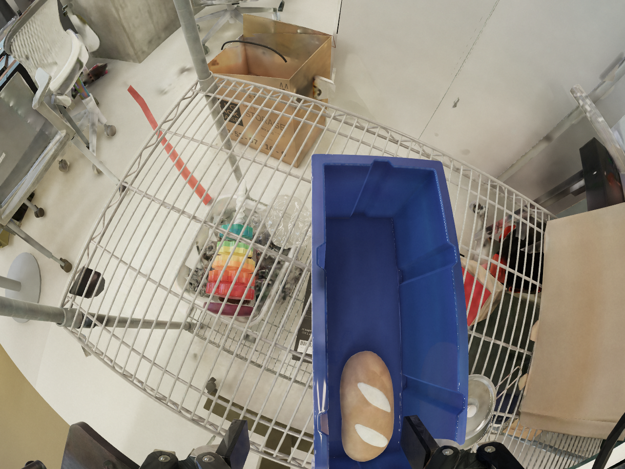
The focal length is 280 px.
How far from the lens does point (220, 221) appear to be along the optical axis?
2.994 feet

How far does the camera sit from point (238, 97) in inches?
37.12

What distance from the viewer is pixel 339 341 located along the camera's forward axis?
0.327m

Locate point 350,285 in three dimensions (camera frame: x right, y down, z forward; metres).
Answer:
(0.048, 0.063, 0.349)

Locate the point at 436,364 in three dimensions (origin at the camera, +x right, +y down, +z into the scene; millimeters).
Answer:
(123, 129, 241)

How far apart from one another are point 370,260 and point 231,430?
27.9 cm

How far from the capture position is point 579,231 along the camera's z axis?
1.081ft

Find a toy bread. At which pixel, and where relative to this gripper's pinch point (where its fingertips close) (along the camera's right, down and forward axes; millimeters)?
(356, 383), offset (39, 45, 128)

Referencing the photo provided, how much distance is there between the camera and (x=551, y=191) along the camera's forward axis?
2.027ft

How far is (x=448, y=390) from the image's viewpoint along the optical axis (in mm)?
222

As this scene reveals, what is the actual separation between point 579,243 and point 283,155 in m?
0.519

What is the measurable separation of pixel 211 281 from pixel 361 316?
1.683 ft

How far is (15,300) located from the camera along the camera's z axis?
21.7 centimetres

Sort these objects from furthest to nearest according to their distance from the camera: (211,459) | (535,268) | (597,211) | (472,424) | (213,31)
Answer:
(213,31)
(535,268)
(597,211)
(472,424)
(211,459)

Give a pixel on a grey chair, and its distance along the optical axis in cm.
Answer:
[29, 140], 61.6 cm

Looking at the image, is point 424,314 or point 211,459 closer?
point 211,459

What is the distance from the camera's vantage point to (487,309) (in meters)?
0.525

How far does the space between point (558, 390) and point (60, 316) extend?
29.87 inches

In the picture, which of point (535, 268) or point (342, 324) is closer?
point (342, 324)

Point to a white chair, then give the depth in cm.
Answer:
[55,44], 68.2 cm
